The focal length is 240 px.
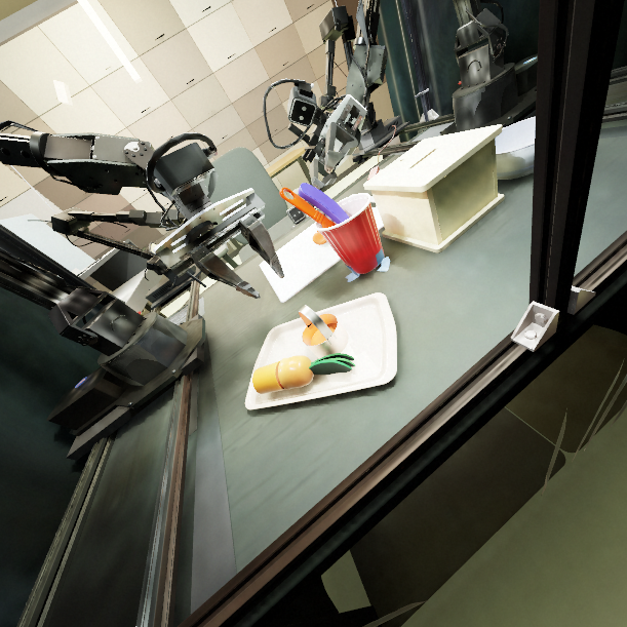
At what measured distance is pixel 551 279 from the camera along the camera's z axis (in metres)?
0.159

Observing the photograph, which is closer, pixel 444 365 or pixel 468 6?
pixel 444 365

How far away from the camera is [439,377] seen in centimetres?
23.3

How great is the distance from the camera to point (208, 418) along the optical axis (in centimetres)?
39.1

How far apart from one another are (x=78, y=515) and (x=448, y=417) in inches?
20.49

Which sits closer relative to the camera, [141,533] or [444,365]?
[444,365]

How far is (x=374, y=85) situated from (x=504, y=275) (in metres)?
0.485

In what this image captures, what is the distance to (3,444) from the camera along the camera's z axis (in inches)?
17.19

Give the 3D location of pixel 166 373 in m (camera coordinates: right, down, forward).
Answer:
(-0.259, 0.106, 0.482)

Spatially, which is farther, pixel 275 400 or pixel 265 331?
pixel 265 331

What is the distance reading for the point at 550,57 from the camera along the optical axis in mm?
92

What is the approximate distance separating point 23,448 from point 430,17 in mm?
1333

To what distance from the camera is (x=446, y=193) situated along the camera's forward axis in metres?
0.313

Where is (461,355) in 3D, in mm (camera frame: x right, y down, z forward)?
(159, 42, 234)

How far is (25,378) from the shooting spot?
1.730ft

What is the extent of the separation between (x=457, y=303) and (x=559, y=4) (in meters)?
0.238

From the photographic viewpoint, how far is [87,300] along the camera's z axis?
1.526 ft
